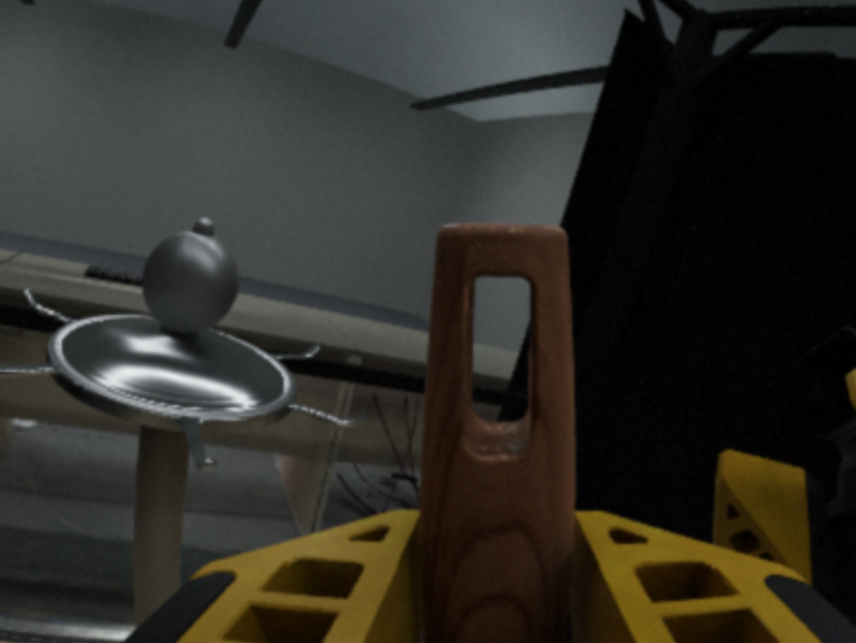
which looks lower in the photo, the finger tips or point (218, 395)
the finger tips

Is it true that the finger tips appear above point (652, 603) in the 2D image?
yes

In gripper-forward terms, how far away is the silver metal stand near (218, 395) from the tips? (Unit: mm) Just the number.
58

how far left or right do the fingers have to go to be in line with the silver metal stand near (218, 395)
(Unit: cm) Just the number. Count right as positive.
-7.7

